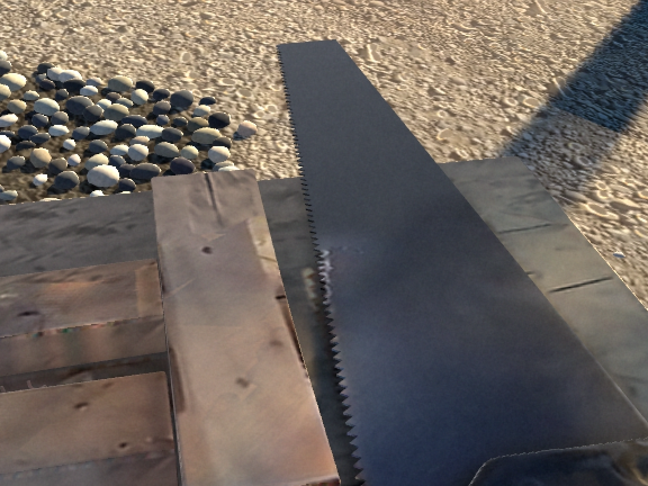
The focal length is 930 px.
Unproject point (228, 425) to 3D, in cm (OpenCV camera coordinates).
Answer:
(-3.1, 6.0, 30.9)

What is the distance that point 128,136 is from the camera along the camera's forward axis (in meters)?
2.077

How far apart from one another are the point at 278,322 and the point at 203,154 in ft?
5.602

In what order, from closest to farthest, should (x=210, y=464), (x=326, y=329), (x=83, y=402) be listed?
(x=210, y=464) < (x=83, y=402) < (x=326, y=329)

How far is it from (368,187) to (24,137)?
1.735 m

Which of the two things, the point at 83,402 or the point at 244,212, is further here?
the point at 244,212

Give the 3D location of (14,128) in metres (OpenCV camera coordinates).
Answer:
(-0.698, -0.257, 2.100)

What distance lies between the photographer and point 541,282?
0.423 meters

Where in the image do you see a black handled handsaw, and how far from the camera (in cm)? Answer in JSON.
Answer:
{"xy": [422, 345], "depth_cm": 37.3}

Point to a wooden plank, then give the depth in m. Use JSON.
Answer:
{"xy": [261, 440], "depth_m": 0.304}

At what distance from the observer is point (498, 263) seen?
1.391ft

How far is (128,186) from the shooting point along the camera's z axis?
188.8 centimetres

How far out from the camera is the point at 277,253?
1.430 feet

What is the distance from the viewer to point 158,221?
0.407 m

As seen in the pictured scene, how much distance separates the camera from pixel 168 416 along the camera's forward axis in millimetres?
321

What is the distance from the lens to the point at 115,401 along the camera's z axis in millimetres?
326

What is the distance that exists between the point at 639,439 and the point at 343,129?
27.5 centimetres

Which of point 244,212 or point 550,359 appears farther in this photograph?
point 244,212

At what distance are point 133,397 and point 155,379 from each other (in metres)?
0.011
